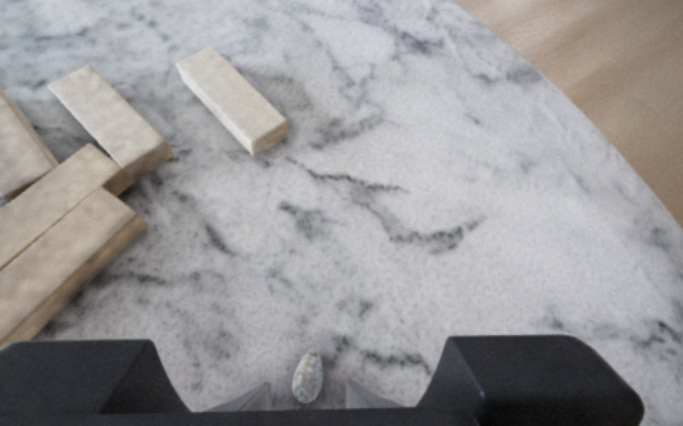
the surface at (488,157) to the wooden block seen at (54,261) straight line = 232 mm.
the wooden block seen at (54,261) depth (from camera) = 147 mm.
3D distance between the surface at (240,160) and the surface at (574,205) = 196 mm.
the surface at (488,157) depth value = 214 mm.
